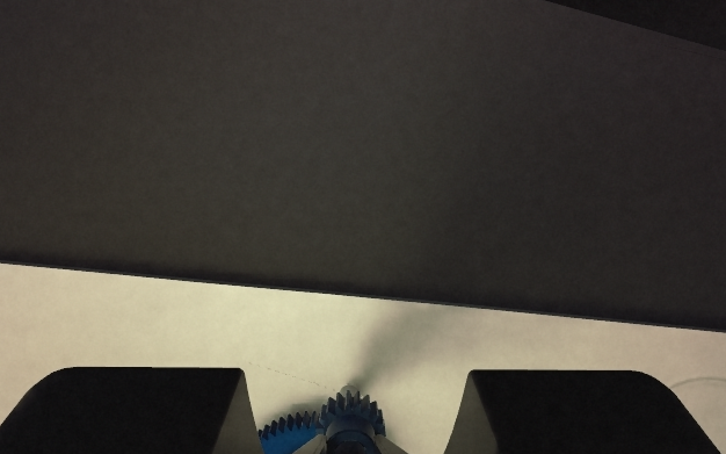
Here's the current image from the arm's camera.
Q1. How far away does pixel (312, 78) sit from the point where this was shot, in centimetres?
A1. I'd estimate 18.7 cm.

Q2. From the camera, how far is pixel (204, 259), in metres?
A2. 0.190 m from the camera.

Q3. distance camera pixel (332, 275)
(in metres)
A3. It's about 0.192 m away.

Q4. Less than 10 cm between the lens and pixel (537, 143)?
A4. Nope.

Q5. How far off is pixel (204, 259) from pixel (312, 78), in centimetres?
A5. Around 8.0 cm, point to point.

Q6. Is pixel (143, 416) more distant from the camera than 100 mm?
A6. Nope.

